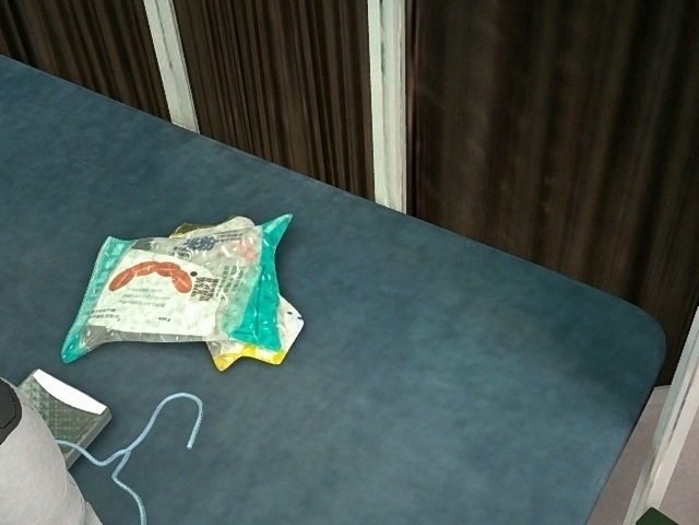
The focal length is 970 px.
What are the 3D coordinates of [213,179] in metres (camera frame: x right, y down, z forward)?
(-0.173, -0.105, 1.233)

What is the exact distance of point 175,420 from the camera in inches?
39.05

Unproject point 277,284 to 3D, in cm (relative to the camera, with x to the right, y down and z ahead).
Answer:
(-8.0, 2.5, 108.7)

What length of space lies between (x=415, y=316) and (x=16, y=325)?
1.471 feet

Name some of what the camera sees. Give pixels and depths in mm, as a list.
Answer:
- plastic food bag [225,353]: 1032 mm
- light blue clothes hanger [75,446]: 890 mm

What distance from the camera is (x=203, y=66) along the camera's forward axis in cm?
163.0

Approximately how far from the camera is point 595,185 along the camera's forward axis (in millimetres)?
1344

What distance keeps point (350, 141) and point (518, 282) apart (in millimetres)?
375

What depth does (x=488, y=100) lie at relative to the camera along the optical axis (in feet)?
3.956

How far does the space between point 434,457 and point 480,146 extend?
47.4 centimetres

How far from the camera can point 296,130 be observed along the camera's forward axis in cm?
147.3

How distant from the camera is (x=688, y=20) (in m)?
1.152

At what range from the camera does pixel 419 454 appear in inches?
37.38

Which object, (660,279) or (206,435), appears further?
(660,279)

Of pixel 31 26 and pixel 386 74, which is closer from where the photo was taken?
pixel 386 74

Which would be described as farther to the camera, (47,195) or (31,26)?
(31,26)

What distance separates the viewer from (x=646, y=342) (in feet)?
3.361
